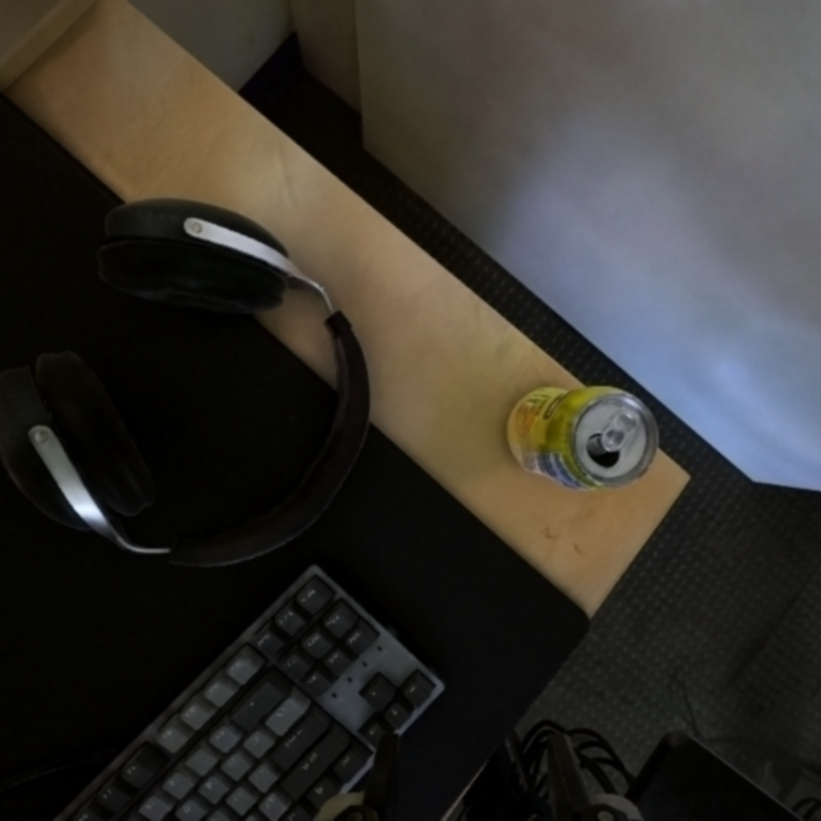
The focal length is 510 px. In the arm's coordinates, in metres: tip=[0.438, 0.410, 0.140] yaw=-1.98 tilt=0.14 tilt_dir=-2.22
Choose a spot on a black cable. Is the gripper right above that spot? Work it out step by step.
Black cable: at (76, 761)
Spot straight below the gripper: (424, 577)
Error right in the image: about -0.230 m
Error up in the image: about -0.107 m
Image right, in the arm's axes = (cos(yaw), sin(yaw)) = (cos(-1.98), sin(-1.98)) = (-0.398, -0.917)
Image up, in the arm's axes = (-sin(yaw), cos(yaw)) = (0.917, -0.398)
Move = error right * image right + error up * image up = -0.230 * (-0.398, -0.917) + (-0.107) * (0.917, -0.398) = (-0.007, 0.253) m
Goal = tip + move = (0.438, 0.410) + (-0.007, 0.253) = (0.431, 0.663) m
Length of the move = sqrt((-0.007)^2 + 0.253^2) = 0.253 m
Lined up (within 0.02 m)? 0.253 >= 0.02, so no
